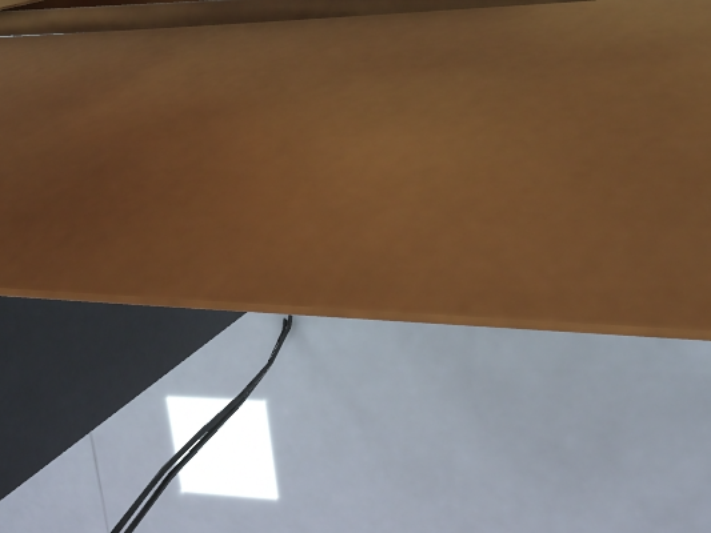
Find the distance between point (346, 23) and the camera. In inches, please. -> 8.5
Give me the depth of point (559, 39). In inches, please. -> 7.3
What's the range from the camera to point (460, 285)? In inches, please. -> 5.4
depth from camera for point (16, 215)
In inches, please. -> 6.9
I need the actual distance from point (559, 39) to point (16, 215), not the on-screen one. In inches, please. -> 4.8
